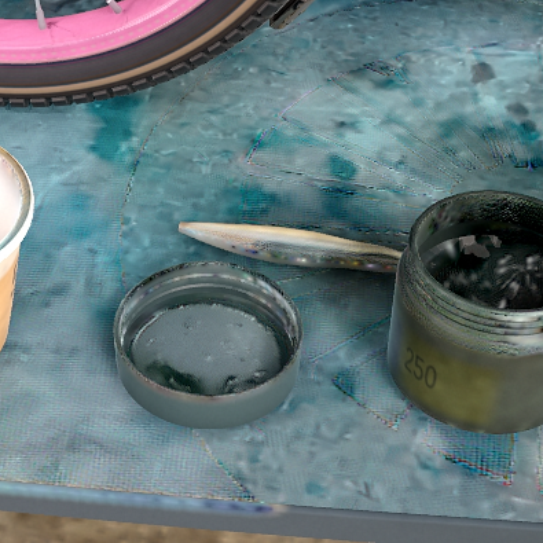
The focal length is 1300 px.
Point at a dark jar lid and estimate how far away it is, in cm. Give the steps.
Pixel: (230, 333)
Edge pixels: (115, 345), (302, 345)
Size in the image = 302 - 115 = 187 px
Real size ≈ 8.8 cm
Distance from the camera = focal length · real size / size in the image = 1300 · 8.8 / 187 = 61.2 cm
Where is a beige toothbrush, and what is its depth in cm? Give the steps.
Pixel: (264, 241)
Edge pixels: (287, 265), (292, 228)
Size in the image = √((292 - 287)² + (265 - 228)²) = 37 px
Real size ≈ 2.0 cm
Distance from the camera = focal length · real size / size in the image = 1300 · 2.0 / 37 = 70.3 cm
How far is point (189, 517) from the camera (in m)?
0.584
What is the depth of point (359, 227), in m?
0.711
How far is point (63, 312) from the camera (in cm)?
66.9
